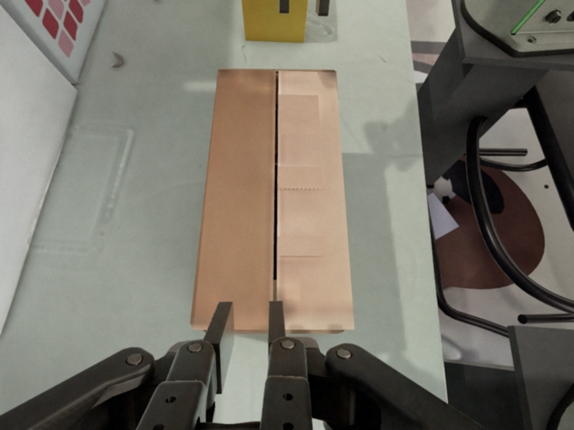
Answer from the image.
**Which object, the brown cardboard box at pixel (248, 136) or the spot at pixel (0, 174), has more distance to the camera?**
The spot at pixel (0, 174).

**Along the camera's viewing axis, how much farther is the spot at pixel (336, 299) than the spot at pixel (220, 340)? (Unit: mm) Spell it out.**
Ninety-eight millimetres.

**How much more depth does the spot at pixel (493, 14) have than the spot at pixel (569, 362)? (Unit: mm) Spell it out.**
One hundred thirty-nine millimetres.

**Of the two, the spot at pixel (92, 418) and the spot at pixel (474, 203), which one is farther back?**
The spot at pixel (474, 203).

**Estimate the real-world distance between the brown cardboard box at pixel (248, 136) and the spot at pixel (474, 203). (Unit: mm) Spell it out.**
Five hundred twenty-three millimetres.

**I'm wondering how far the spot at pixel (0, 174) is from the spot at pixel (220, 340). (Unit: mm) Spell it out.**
Three hundred forty-three millimetres.

